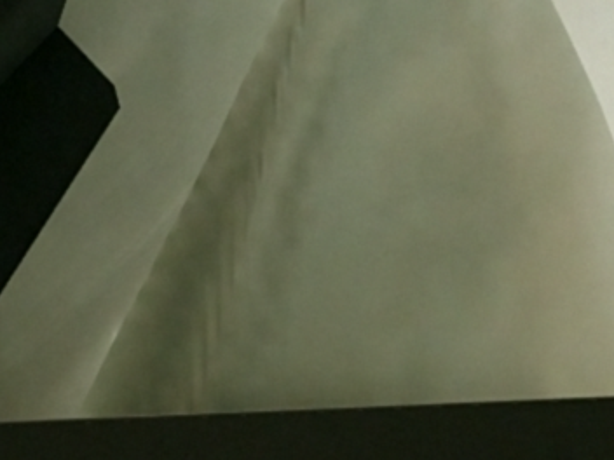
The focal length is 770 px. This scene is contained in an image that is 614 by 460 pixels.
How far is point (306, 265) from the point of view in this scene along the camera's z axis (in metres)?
0.075

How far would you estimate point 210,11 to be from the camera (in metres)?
0.192

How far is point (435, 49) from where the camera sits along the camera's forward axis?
84mm

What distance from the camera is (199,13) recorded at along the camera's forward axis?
0.187m

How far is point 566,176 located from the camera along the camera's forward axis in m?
0.093

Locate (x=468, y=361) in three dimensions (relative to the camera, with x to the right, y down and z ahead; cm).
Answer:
(1.7, 1.4, 8.0)

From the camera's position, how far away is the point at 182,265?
0.081 metres

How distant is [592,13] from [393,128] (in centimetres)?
59.0

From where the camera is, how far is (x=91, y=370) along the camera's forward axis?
45.2cm

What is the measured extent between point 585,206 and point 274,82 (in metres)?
0.043

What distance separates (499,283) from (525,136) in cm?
1.9

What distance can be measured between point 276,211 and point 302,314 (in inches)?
0.40

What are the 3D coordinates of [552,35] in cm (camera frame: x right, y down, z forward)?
(3.2, -2.6, 9.7)

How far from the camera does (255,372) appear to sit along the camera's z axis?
0.237ft

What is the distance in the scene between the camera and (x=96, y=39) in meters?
0.154

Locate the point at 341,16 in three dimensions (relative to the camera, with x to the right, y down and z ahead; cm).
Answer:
(0.4, -2.2, 8.1)
